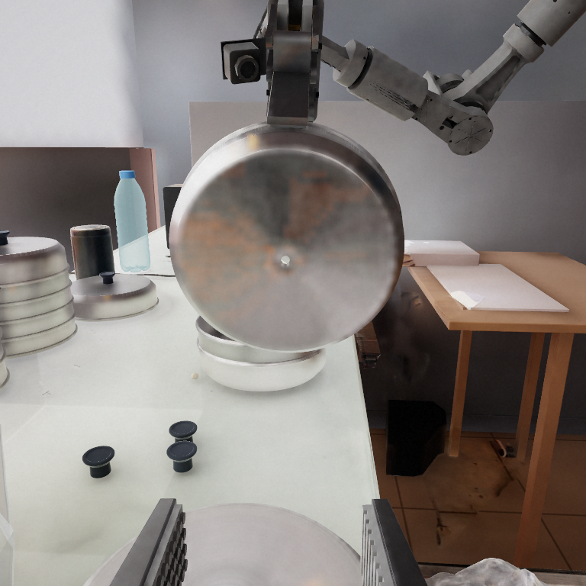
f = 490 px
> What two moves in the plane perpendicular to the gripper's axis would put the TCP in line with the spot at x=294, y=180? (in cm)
It's 0.7 cm right and 10.8 cm up.
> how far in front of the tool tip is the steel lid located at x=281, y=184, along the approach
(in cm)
16.0 cm along the approach axis.
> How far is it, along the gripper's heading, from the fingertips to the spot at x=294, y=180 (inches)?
Approx. 6.3 in.
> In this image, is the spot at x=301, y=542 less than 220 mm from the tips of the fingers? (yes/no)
yes
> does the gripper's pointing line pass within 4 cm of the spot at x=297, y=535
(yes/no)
no
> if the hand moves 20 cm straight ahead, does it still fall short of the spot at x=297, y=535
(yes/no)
no
